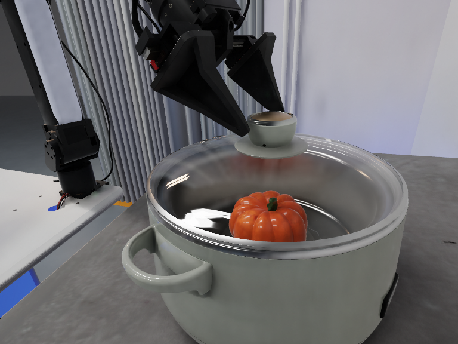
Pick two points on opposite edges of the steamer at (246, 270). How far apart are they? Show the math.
True size ~ 19.8 cm
Edge pixels: (124, 267), (398, 274)
Apparent size = sqrt((398 - 124)**2 + (274 - 267)**2) = 274 px
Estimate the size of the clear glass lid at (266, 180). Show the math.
True size ~ 22.2 cm
Edge pixels: (147, 180), (404, 180)
Apparent size = 404 - 147 = 257 px
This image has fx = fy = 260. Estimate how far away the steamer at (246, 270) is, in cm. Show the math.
Depth = focal length * true size / apparent size = 260 * 19.8 / 274 = 18.8 cm
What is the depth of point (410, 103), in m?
1.160
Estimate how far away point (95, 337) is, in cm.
25.4
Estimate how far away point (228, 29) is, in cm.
22.6
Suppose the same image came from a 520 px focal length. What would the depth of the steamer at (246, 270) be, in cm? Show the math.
Depth = focal length * true size / apparent size = 520 * 19.8 / 274 = 37.6 cm
